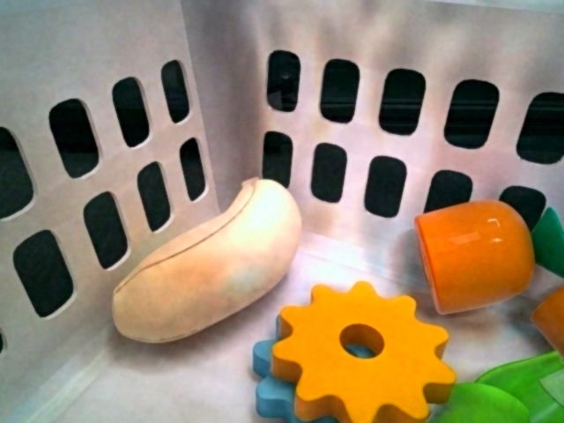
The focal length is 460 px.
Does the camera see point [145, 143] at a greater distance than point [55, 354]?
yes
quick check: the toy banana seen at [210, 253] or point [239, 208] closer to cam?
the toy banana seen at [210, 253]
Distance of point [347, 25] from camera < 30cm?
yes
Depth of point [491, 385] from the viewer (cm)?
13.6cm
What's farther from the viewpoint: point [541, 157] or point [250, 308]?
point [541, 157]
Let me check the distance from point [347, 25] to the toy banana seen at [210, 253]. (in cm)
9.8cm
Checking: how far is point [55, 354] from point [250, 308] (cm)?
6.6cm
